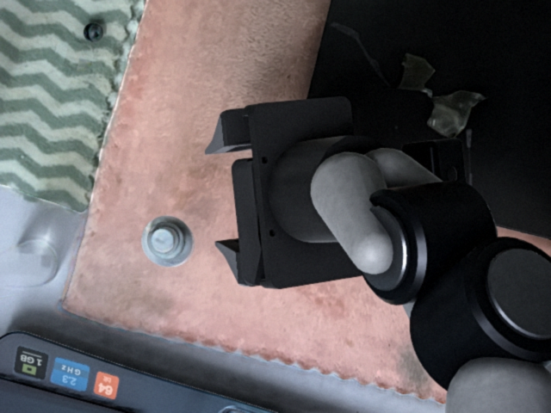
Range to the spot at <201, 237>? 100.5cm
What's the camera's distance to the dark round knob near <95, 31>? 99.4cm
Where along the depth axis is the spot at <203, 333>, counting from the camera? 100.2cm
